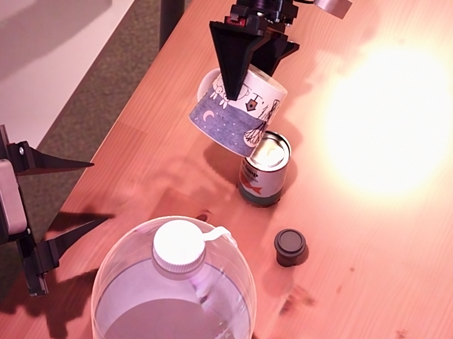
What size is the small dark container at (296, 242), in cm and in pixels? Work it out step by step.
Actual size: about 3.5 cm
Edge pixels: (275, 237), (299, 255)
Apparent size = sqrt((299 - 275)^2 + (255 - 237)^2) = 30 px
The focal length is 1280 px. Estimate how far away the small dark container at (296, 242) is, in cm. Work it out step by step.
Distance from the camera = focal length * actual size / apparent size = 1280 * 3.5 / 30 = 149.3 cm
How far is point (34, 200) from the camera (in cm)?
233.0
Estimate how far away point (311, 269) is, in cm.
147.5
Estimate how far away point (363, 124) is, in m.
1.58
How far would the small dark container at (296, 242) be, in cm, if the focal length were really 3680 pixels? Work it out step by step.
Distance from the camera = focal length * actual size / apparent size = 3680 * 3.5 / 30 = 429.3 cm
